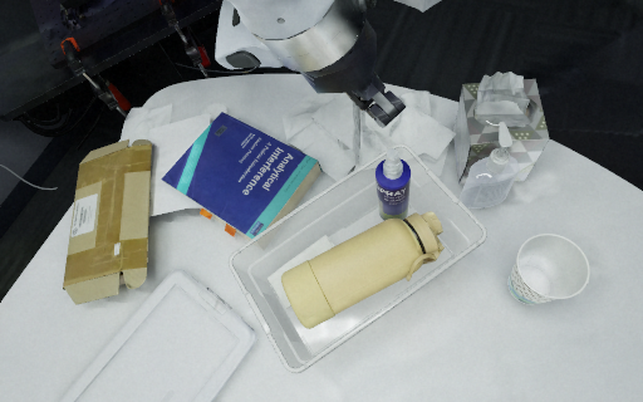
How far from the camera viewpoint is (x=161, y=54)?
996mm

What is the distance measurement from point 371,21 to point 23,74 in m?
1.480

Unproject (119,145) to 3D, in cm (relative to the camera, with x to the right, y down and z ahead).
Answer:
(-40.0, -11.1, 82.2)

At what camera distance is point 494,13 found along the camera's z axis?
1.820 meters

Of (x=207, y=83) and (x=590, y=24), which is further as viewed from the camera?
(x=590, y=24)

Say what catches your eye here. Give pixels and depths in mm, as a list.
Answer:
- blue book (235,152): 783 mm
- white patterned paper cup (539,266): 634 mm
- white tissue (497,97): 627 mm
- yellow cylinder (396,238): 606 mm
- brown cardboard box (119,256): 704 mm
- clear pump bottle (490,189): 635 mm

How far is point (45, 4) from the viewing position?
90.3 centimetres

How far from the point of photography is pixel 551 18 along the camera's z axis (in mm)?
1757

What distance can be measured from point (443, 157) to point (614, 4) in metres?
1.592

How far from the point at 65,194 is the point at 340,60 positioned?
1822 mm

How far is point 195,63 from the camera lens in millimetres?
877

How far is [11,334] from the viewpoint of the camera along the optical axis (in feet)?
2.441

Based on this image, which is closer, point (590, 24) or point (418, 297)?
point (418, 297)

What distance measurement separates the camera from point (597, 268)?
24.94 inches

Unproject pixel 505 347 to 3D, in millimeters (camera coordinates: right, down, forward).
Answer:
(270, 215, 608)

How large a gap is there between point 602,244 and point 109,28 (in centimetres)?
97.6

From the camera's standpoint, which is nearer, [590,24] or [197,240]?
[197,240]

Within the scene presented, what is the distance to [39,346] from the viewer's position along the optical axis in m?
0.726
